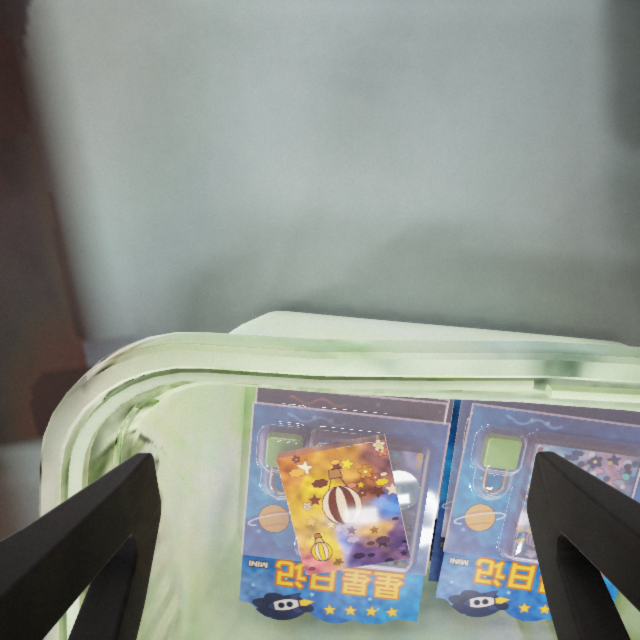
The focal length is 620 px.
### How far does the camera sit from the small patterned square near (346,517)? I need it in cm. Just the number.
30.2

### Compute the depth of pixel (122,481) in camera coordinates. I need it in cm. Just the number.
9.7

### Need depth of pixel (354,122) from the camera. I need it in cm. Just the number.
34.8

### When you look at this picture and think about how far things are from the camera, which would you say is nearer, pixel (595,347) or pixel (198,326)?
pixel (595,347)

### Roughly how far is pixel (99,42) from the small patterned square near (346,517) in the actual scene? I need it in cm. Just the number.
28.6

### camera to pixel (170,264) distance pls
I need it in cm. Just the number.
37.1

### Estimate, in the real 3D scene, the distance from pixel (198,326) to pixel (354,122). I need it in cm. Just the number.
15.1

